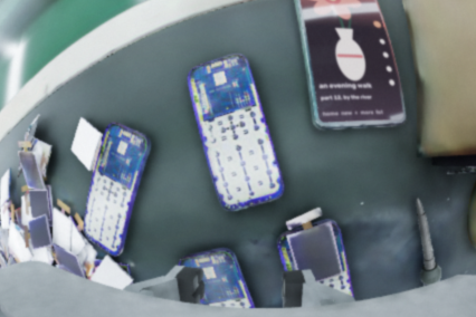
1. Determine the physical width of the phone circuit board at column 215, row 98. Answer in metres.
0.05 m
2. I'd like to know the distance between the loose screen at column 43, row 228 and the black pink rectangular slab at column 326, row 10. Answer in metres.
0.35 m
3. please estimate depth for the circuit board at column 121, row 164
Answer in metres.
0.16 m
